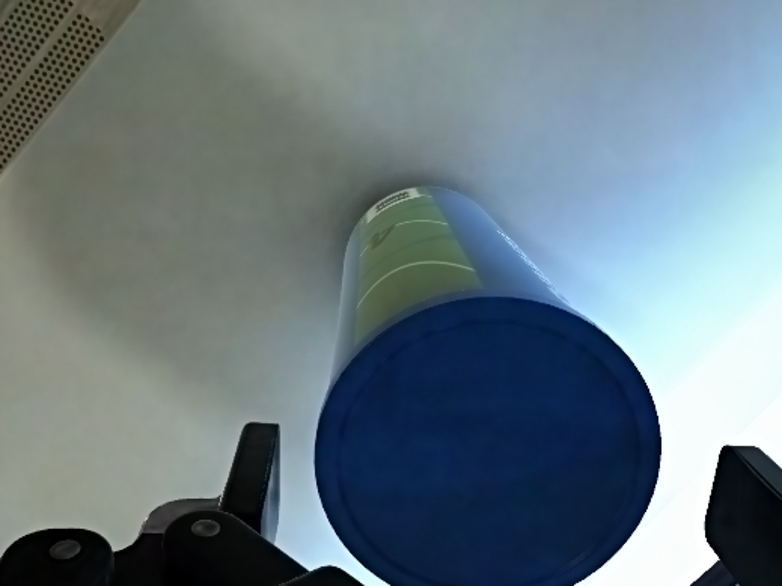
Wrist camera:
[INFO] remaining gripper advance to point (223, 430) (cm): 21.2
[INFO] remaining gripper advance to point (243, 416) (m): 0.212
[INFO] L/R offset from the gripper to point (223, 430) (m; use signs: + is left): +0.095
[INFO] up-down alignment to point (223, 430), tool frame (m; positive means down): +0.094
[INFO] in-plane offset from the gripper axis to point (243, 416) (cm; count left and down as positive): +8.4, +8.6
